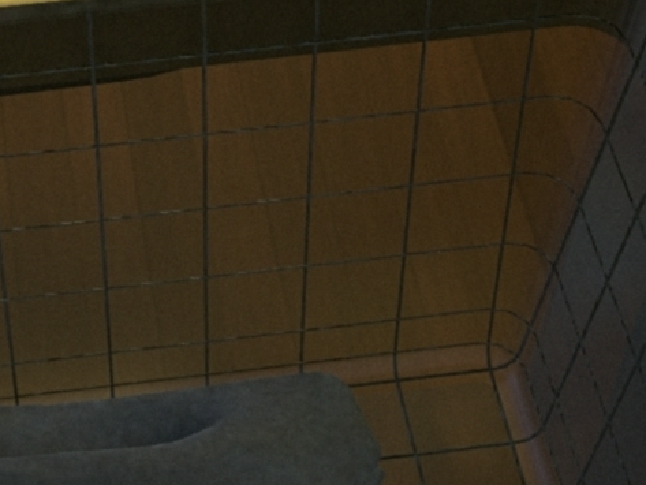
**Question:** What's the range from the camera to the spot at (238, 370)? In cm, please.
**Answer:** 68.3 centimeters

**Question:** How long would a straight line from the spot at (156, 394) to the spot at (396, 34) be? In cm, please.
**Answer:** 15.0 centimeters

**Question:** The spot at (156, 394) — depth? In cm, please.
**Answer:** 64.2 centimeters

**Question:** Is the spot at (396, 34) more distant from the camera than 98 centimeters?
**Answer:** no

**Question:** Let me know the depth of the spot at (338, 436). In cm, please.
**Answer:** 63.6 centimeters

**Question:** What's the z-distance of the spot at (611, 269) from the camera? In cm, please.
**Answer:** 61.1 centimeters

